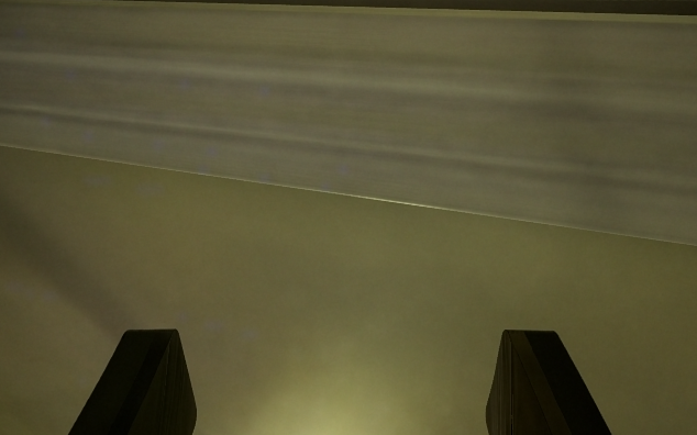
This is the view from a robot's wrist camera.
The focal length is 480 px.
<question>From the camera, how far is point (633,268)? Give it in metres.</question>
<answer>~0.183 m</answer>
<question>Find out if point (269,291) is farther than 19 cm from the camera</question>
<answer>yep</answer>
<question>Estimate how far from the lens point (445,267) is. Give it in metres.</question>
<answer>~0.215 m</answer>
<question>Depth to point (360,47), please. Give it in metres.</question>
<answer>~0.156 m</answer>
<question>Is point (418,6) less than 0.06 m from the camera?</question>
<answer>nope</answer>
